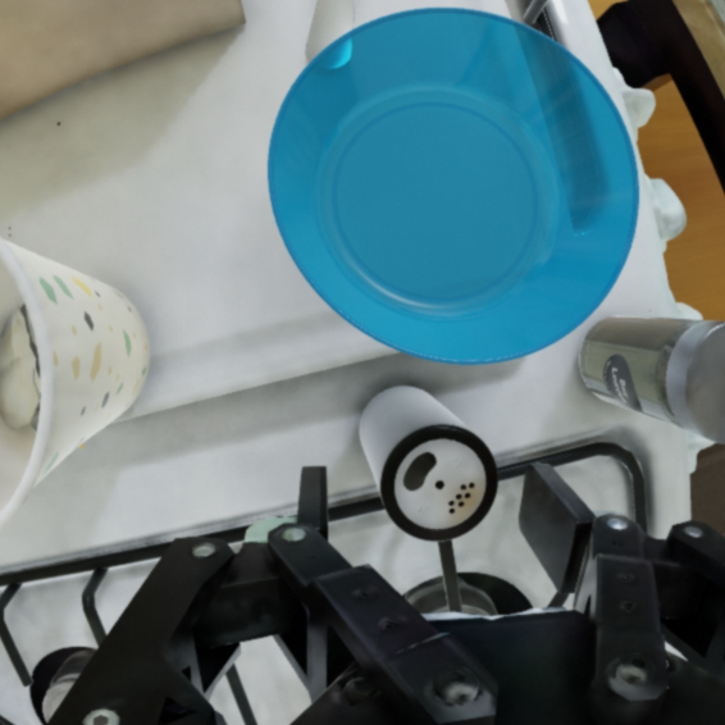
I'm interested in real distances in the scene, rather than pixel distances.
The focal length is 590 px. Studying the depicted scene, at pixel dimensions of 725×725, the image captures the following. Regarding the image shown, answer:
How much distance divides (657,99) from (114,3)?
140.8 centimetres

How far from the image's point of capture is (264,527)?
13.0 centimetres

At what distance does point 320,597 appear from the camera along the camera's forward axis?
0.092 meters

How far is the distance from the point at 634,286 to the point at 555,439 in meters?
0.088

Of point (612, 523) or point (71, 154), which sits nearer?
point (612, 523)

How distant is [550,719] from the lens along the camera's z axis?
0.070m

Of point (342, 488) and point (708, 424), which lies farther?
point (342, 488)

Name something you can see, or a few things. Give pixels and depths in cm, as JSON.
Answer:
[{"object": "container", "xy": [414, 470], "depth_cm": 18.3}, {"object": "grating", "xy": [126, 557], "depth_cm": 26.8}, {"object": "blue plastic bowl", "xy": [493, 247], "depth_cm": 22.4}]

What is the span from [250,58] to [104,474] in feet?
0.663

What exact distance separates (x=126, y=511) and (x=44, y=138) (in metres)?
0.179

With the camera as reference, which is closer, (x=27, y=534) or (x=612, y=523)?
(x=612, y=523)

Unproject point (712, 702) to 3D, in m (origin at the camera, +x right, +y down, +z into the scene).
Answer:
(0.056, 0.050, 0.069)

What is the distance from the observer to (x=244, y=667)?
304 mm

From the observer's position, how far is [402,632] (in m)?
0.082

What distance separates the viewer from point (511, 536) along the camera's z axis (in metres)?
0.307

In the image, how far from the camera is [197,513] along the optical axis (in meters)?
0.269

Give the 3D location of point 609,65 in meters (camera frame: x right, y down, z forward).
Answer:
(0.129, -0.159, 0.267)

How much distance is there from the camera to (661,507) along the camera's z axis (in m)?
0.285
